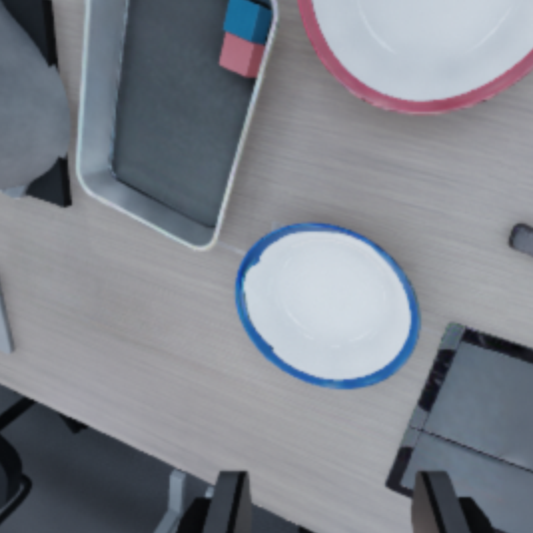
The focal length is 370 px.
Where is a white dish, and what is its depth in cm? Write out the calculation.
Position in the image: (322, 276)
Opposite edges: (236, 306), (419, 306)
Size in the image = 419 - 236 = 183 px
Physical size ≈ 14.3 cm
Distance from the camera = focal length · physical size / size in the image = 370 · 14.3 / 183 = 28.9 cm
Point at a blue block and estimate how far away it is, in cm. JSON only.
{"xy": [240, 14], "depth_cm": 22.5}
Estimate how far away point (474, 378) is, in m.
0.298
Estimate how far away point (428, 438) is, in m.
0.336
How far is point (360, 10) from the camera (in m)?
0.221
